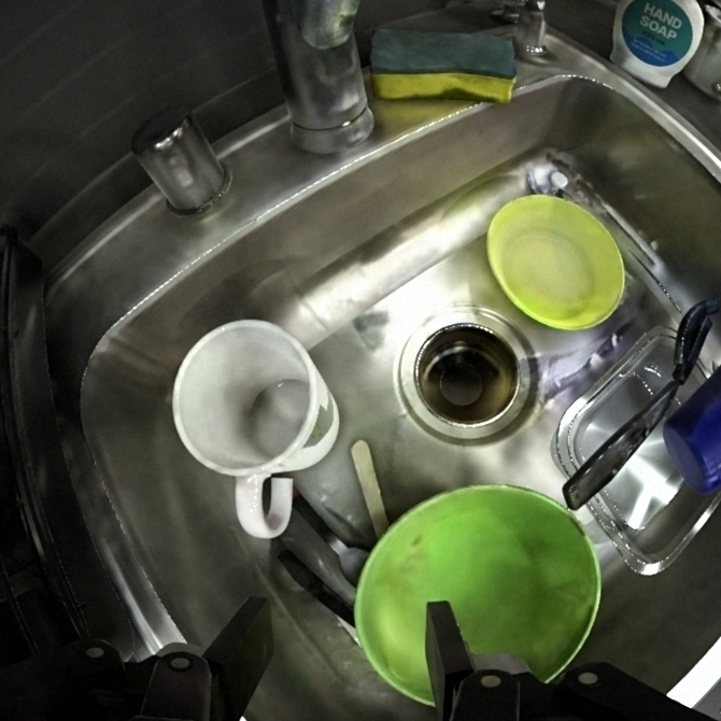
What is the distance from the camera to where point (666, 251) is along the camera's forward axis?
0.287 metres

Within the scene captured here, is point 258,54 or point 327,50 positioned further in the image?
point 258,54

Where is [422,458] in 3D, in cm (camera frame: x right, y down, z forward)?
(4.7, 7.6, 29.1)

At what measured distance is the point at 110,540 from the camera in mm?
168

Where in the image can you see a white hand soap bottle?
(646, 29)

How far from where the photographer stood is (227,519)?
278 mm

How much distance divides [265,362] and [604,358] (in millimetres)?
280

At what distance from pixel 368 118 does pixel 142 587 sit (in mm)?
307

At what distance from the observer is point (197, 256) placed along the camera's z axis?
0.212 m

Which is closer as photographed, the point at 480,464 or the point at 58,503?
the point at 58,503

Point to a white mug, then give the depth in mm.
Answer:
(252, 397), 302 mm

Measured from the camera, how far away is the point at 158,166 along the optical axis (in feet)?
0.594

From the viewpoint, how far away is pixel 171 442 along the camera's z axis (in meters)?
0.288

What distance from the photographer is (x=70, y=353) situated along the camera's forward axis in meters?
0.206

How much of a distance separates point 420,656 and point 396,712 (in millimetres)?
83

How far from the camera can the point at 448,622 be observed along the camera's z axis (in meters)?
0.083

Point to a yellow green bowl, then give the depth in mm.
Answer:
(571, 248), 316 mm

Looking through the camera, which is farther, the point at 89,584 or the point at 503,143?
the point at 503,143

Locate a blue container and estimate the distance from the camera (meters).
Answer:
(702, 436), 0.175 meters

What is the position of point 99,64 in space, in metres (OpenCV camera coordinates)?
(-0.193, -0.212, 0.180)

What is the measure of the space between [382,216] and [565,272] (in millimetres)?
172
